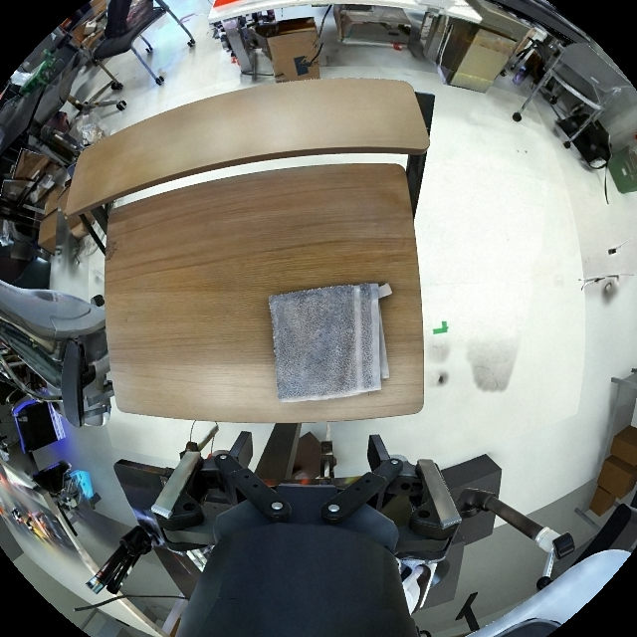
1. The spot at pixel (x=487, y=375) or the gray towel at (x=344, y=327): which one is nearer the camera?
the gray towel at (x=344, y=327)
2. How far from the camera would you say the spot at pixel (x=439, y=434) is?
114.1 cm
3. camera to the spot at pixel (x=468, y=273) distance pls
111.1 cm
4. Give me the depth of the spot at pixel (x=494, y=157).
107.9 cm
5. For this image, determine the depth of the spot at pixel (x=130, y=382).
45.3 cm
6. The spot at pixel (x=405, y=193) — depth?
42.3 cm
